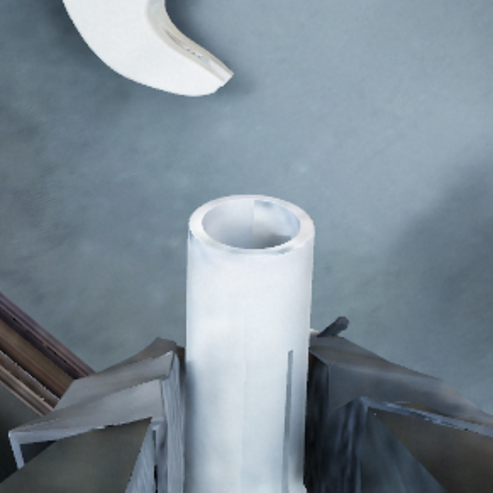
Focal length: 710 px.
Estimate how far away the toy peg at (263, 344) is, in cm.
8.2
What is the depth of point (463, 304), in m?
0.25
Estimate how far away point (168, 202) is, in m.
0.26
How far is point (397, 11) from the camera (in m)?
0.22
